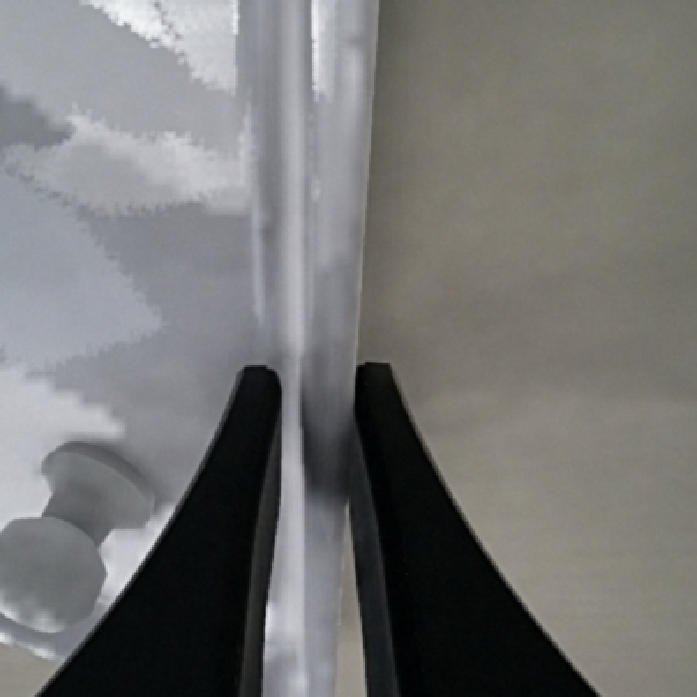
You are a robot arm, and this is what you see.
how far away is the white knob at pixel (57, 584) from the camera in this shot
142 mm from the camera.
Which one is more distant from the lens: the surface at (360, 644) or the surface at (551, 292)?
The surface at (360, 644) is further.
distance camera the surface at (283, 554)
It's 168 mm away.
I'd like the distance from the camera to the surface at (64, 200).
Around 114 mm.
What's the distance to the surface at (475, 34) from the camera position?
Estimated at 94 mm.
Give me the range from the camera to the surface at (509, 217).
Approximately 111 mm.
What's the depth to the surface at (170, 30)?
About 89 mm.
